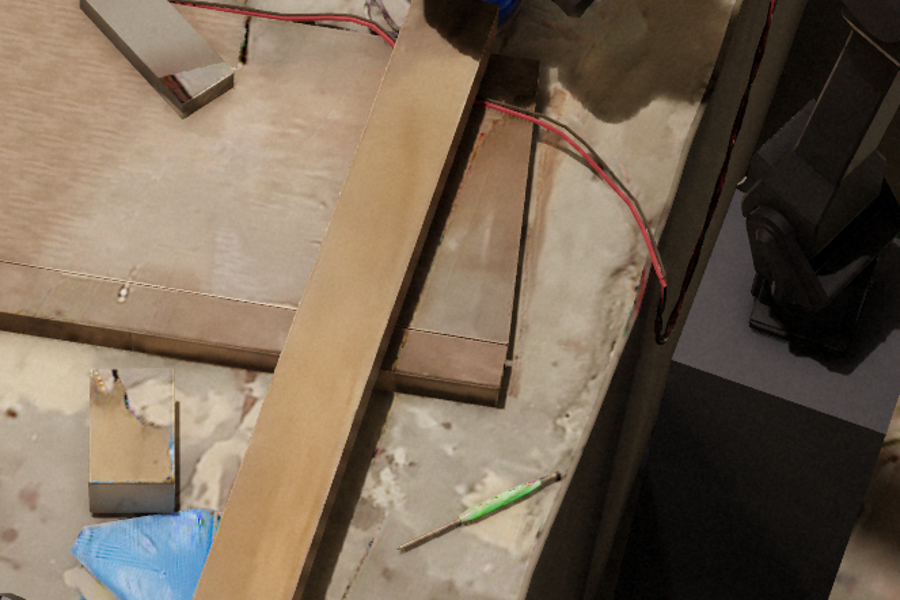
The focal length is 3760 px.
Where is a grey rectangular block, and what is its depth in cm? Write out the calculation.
Pixel: (192, 72)
Edges: (130, 63), (182, 16)
Apparent size = sqrt((182 - 130)^2 + (63 - 16)^2) = 70 px
True size ≈ 4.5 cm
Distance from the camera = focal length * true size / apparent size = 3760 * 4.5 / 70 = 241.7 cm
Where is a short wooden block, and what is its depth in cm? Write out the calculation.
Pixel: (118, 409)
Edges: (131, 369), (131, 512)
Apparent size = 512 - 369 = 143 px
True size ≈ 8.6 cm
Distance from the camera = focal length * true size / apparent size = 3760 * 8.6 / 143 = 226.1 cm
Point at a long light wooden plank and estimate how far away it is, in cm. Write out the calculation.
Pixel: (273, 475)
Edges: (305, 288), (396, 320)
Apparent size = sqrt((396 - 305)^2 + (320 - 288)^2) = 96 px
True size ≈ 6.0 cm
Distance from the camera = focal length * true size / apparent size = 3760 * 6.0 / 96 = 235.0 cm
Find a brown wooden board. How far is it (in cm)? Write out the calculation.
Pixel: (231, 342)
Edges: (66, 340), (76, 274)
Apparent size = sqrt((76 - 66)^2 + (340 - 274)^2) = 67 px
True size ≈ 4.1 cm
Distance from the camera = focal length * true size / apparent size = 3760 * 4.1 / 67 = 230.1 cm
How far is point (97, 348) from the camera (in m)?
2.324
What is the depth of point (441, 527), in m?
2.262
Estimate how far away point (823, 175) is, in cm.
222.8
